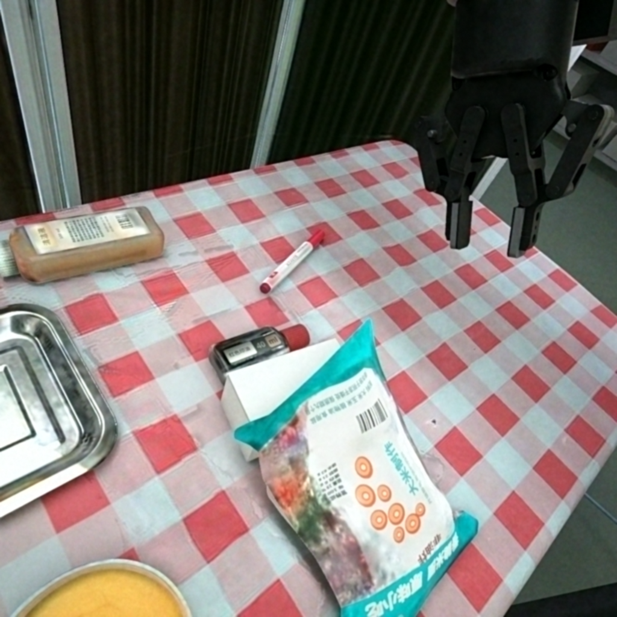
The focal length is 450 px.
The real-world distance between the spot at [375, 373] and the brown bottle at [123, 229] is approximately 30.9 centimeters.
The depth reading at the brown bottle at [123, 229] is 48.5 centimeters.
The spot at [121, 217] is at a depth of 49.6 centimeters.
